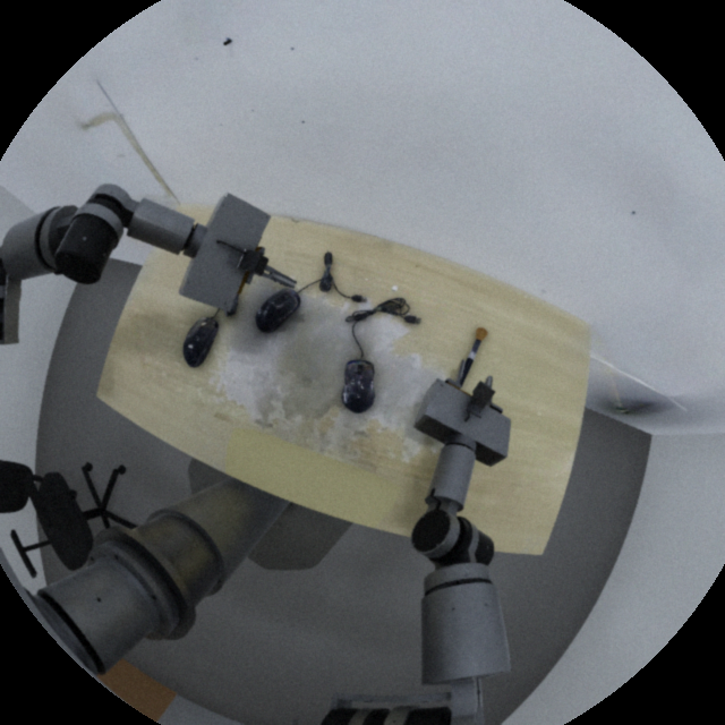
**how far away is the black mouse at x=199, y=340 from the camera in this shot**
It's roughly 0.526 m from the lens.

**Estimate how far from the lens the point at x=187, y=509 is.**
Depth: 0.339 m.

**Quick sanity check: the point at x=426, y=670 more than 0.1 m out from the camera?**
Yep

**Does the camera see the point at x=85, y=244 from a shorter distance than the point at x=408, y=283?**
Yep

